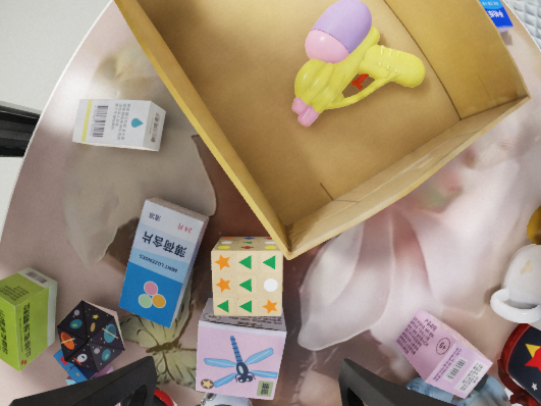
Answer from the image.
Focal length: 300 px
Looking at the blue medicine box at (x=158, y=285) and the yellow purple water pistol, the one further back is the blue medicine box.
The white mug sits 21.5 centimetres from the camera.
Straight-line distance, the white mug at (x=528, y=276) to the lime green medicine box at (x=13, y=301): 48.8 centimetres.
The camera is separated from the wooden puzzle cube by 20.2 centimetres.
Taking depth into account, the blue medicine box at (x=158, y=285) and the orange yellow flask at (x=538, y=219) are 41.1 centimetres apart.
